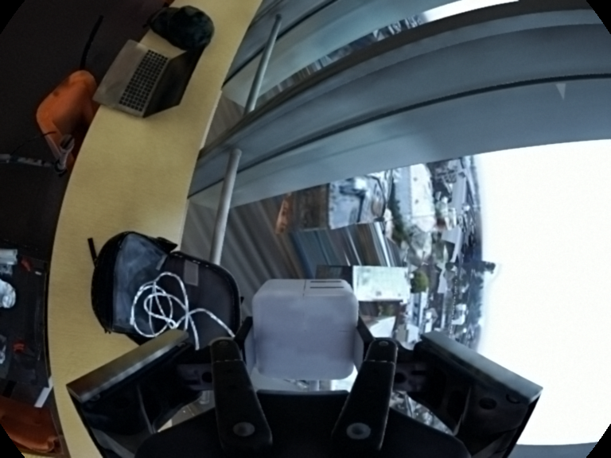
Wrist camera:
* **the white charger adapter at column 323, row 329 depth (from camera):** 0.12 meters
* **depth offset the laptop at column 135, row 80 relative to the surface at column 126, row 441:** 0.65 meters
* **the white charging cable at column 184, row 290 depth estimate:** 0.35 meters
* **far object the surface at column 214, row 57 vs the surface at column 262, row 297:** the surface at column 214, row 57
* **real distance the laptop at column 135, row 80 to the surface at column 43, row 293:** 0.83 meters
